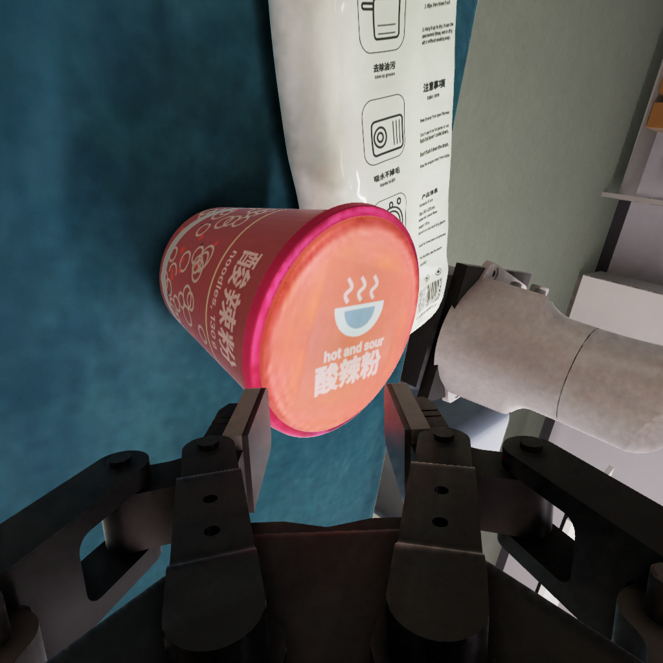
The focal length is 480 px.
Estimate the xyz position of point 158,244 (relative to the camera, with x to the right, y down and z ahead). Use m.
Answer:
(-0.101, -0.051, 0.279)

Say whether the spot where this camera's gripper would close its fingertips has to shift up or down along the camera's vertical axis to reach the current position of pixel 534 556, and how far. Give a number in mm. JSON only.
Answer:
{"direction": "down", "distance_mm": 19}

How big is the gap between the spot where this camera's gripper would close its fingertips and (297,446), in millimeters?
302

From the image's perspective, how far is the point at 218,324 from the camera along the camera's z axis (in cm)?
22.5

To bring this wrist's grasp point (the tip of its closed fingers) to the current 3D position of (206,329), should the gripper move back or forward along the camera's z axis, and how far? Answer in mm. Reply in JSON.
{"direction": "forward", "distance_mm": 86}

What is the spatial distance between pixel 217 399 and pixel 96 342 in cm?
10.4

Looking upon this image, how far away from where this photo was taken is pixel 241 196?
1.011 feet

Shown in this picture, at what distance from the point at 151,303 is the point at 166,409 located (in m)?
0.078

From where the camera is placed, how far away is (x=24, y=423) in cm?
25.8

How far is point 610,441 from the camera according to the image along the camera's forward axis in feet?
1.565

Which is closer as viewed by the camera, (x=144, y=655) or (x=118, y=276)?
(x=144, y=655)

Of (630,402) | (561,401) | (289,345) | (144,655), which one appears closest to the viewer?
(144,655)

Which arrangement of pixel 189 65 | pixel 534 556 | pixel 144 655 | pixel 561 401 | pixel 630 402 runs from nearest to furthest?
pixel 144 655 → pixel 534 556 → pixel 189 65 → pixel 630 402 → pixel 561 401

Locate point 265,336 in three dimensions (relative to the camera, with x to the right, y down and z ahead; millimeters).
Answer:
(-27, 2, 197)

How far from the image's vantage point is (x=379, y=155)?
0.295 m

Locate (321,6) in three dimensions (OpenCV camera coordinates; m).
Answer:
(-0.005, -0.166, 0.244)

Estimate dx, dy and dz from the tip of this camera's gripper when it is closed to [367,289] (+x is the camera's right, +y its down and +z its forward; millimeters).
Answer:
(19, -49, 83)

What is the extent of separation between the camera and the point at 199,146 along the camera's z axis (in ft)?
0.908

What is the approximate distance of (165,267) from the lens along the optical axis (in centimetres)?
27.6

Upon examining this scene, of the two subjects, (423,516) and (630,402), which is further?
(630,402)

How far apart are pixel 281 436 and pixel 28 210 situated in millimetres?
264

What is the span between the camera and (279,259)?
0.195 m

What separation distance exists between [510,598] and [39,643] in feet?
0.231

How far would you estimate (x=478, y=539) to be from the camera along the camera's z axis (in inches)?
2.78

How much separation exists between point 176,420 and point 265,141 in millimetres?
196

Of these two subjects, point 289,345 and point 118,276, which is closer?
point 289,345

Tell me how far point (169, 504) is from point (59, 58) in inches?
8.38
